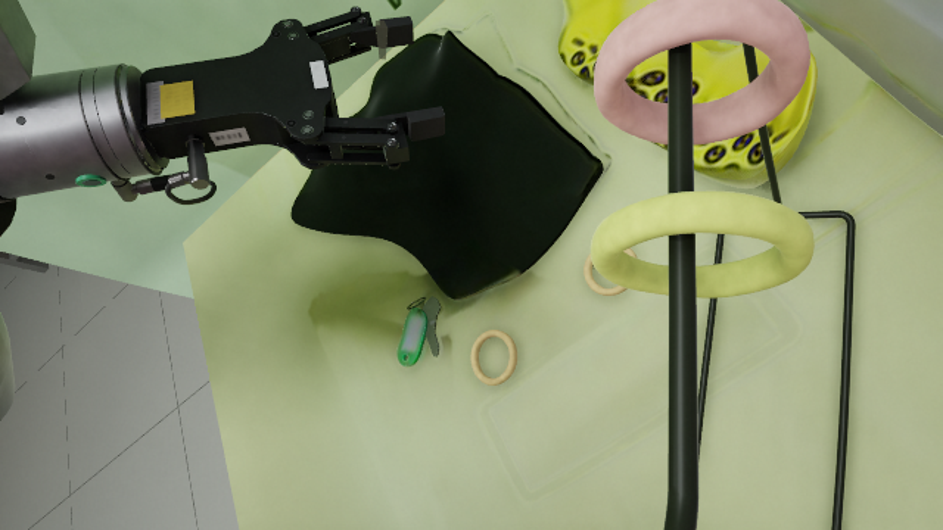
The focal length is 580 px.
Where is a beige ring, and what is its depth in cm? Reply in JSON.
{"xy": [475, 351], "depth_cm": 44.1}
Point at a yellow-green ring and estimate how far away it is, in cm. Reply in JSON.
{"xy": [702, 208], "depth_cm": 9.2}
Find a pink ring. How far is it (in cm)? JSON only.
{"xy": [730, 21], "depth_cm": 10.3}
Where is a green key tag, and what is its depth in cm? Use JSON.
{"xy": [413, 326], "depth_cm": 47.9}
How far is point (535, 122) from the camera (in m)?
0.455
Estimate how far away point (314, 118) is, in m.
0.296
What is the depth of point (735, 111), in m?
0.130
